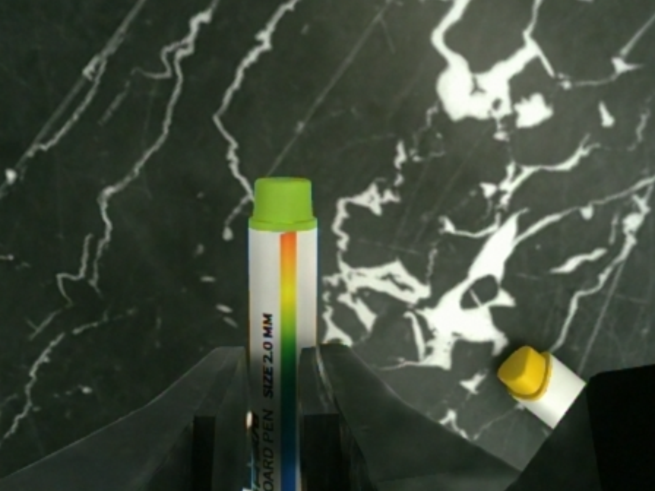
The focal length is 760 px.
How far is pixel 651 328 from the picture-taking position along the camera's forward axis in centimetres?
17.7

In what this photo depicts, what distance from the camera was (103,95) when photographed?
6.16 inches

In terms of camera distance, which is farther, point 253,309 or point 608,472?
point 253,309

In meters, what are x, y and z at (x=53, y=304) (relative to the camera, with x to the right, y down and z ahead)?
(-0.062, 0.013, 0.171)

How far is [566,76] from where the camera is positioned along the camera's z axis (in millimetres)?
158

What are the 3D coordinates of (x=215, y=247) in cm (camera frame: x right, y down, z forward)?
(-2.5, 0.0, 16.8)

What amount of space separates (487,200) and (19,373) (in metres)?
0.114

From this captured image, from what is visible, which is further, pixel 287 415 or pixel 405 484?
pixel 287 415

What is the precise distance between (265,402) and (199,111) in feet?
0.221

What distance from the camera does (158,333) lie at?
0.571 feet

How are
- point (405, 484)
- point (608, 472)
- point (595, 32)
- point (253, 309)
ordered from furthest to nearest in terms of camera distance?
point (595, 32) → point (253, 309) → point (405, 484) → point (608, 472)

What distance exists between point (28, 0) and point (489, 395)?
0.133 m

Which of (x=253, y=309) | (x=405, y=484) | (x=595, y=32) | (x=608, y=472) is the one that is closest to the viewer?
(x=608, y=472)

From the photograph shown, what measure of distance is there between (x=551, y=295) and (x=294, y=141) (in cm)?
6.8

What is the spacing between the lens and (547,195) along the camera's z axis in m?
0.166

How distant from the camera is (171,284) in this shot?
170 millimetres

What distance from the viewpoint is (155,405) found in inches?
3.37

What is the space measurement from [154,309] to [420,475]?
0.395 ft

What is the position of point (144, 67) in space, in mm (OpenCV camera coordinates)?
(-38, -37, 155)

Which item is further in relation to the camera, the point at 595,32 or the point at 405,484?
the point at 595,32

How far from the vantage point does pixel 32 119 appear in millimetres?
158

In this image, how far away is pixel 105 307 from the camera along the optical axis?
0.563ft

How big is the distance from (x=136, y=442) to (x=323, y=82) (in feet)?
0.334
